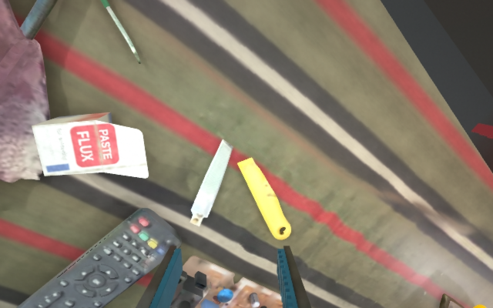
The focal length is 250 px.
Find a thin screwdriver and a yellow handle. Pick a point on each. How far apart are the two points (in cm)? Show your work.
Thin screwdriver: pixel (126, 38), depth ≈ 15.8 cm
Yellow handle: pixel (273, 217), depth ≈ 22.3 cm
Difference across the image ≈ 16.4 cm
Depth difference = 22.3 - 15.8 = 6.5 cm
Distance = √(difference across the image² + depth difference²) = √(16.4² + 6.5²) = 17.6 cm
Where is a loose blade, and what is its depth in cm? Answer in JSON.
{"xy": [223, 152], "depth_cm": 19.7}
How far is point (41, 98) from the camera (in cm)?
15.7
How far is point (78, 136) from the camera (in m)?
0.15
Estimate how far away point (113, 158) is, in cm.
15.5
